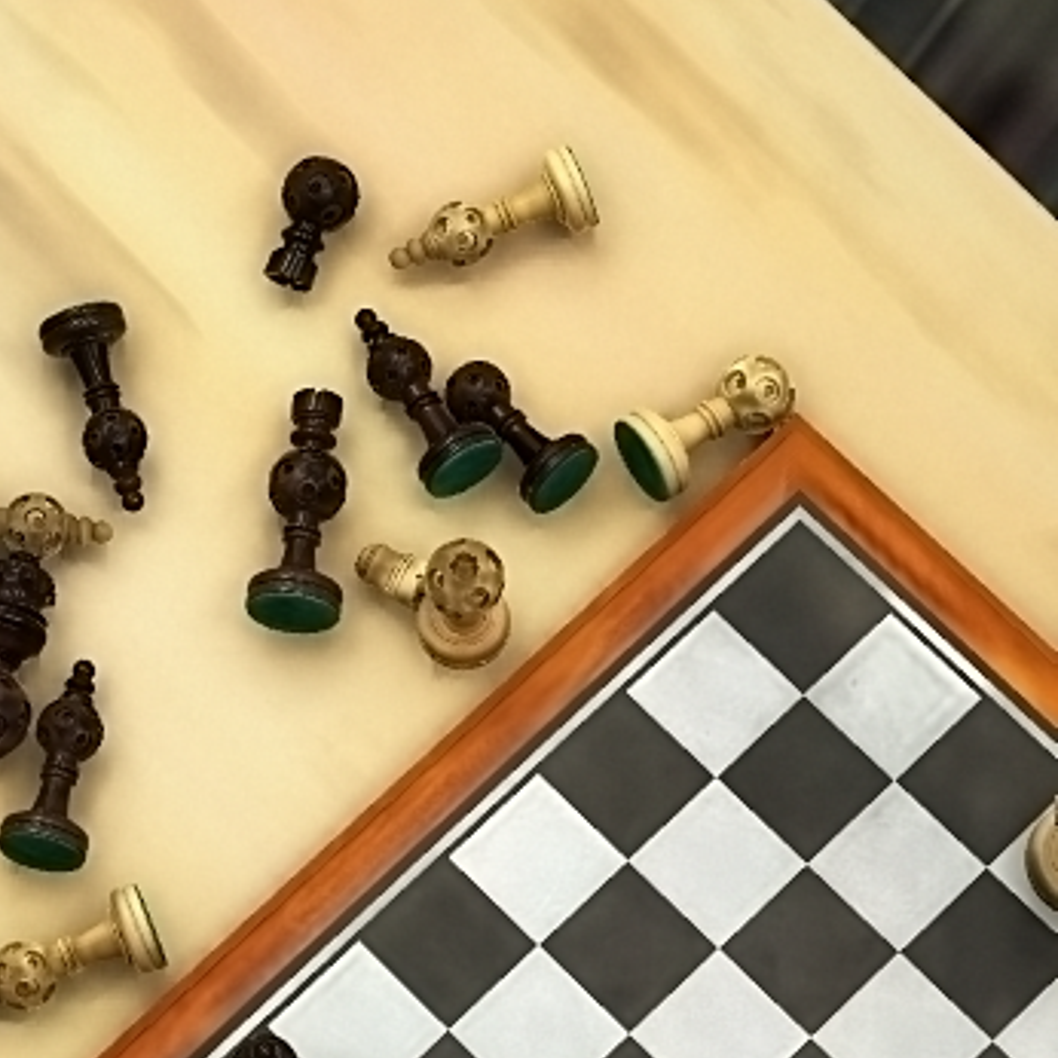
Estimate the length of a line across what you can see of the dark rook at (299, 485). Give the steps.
Real span ≈ 8.1 cm
Endpoints: (292, 632), (304, 389)
Apparent span = √((304 - 292)² + (632 - 389)²) = 243 px
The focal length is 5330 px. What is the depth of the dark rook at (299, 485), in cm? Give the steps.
Depth = focal length × real span / apparent span = 5330 × 8.1 / 243 = 177.7 cm
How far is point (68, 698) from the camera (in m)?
1.71
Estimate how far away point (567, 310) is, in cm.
176.7
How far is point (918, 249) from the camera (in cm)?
177.2
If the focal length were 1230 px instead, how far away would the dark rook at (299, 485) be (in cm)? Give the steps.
Depth = focal length × real span / apparent span = 1230 × 8.1 / 243 = 41.0 cm
